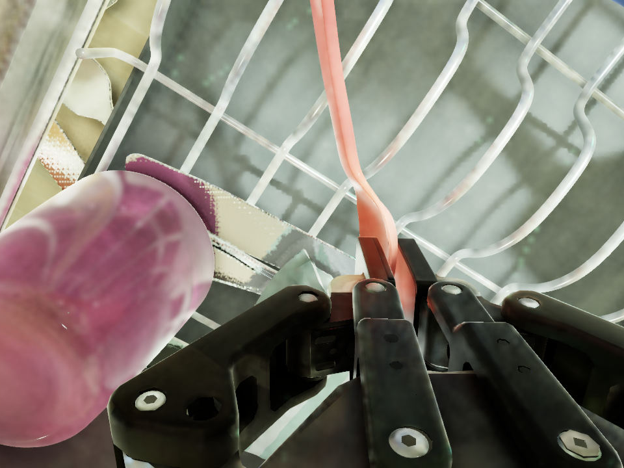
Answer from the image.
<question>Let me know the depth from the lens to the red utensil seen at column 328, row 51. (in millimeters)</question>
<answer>Approximately 139mm.</answer>
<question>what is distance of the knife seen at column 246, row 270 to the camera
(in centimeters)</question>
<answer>Its depth is about 21.0cm.</answer>
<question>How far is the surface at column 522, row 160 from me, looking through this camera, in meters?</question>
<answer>0.240m from the camera.</answer>
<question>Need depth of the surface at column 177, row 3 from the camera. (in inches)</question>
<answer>I'd estimate 7.8in.</answer>
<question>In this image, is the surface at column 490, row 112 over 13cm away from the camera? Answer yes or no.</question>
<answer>Yes.</answer>
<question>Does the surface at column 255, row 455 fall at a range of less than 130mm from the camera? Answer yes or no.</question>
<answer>No.</answer>
